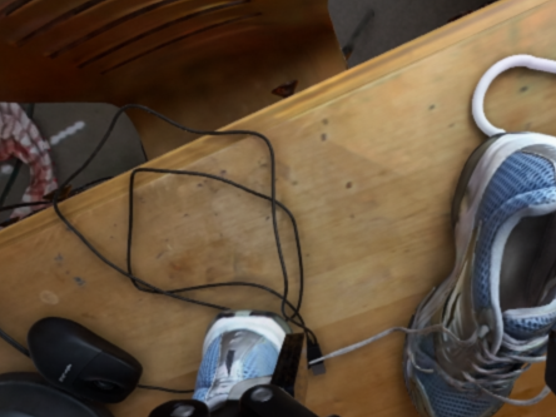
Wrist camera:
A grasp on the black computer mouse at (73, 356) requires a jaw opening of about 5.7 centimetres.
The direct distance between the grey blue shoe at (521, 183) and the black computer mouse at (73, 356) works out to 39.0 centimetres.
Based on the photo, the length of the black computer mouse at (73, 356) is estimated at 10.6 centimetres.
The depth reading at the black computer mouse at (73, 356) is 37.6 centimetres.
